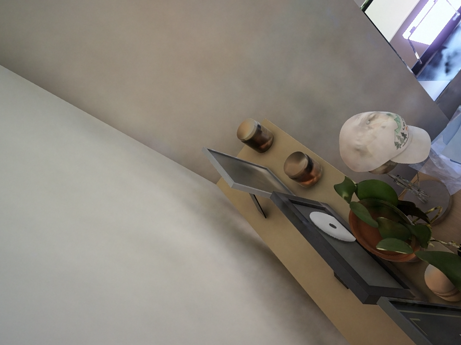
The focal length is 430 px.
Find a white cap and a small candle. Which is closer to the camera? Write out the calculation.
White cap: pixel (387, 133), depth ≈ 115.8 cm
Small candle: pixel (295, 166), depth ≈ 99.1 cm
Depths: 99.1 < 115.8
Answer: small candle
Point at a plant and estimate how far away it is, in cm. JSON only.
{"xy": [382, 226], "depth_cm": 71.3}
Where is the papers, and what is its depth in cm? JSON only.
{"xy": [444, 166], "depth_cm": 159.4}
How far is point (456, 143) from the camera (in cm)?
160.1
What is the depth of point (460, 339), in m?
0.548
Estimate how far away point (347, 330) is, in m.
0.806
